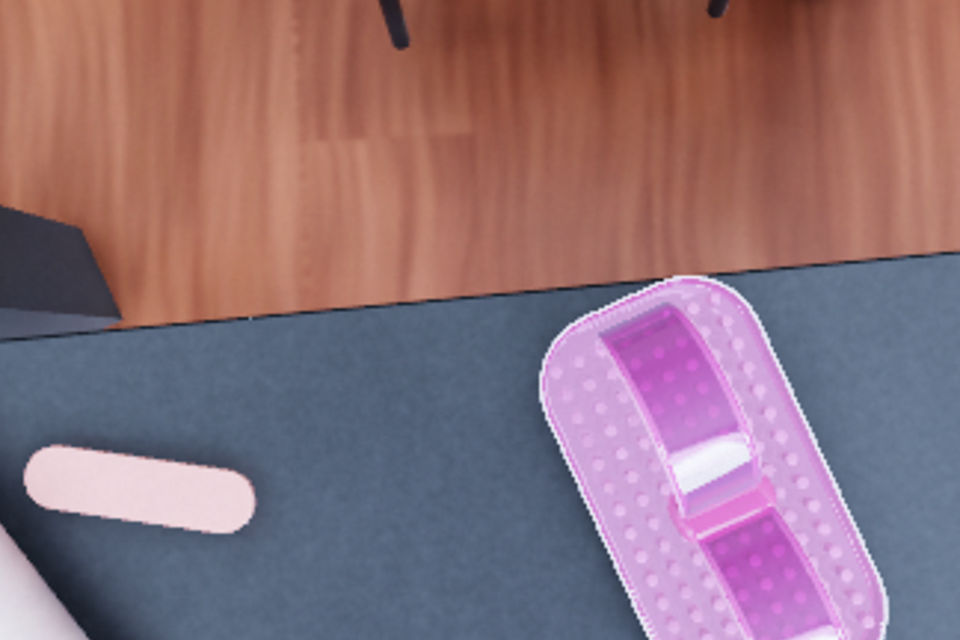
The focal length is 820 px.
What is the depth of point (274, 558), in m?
0.176
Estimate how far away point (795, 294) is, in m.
0.176
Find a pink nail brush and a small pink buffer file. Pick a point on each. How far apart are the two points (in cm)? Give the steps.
Pink nail brush: pixel (739, 463), depth ≈ 13.5 cm
Small pink buffer file: pixel (140, 502), depth ≈ 17.4 cm
Offset across the image ≈ 11.7 cm
Depth offset = 17.4 - 13.5 = 3.9 cm
Distance = sqrt(offset across the image^2 + depth offset^2) = sqrt(11.7^2 + 3.9^2) = 12.3 cm
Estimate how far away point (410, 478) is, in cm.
17.6
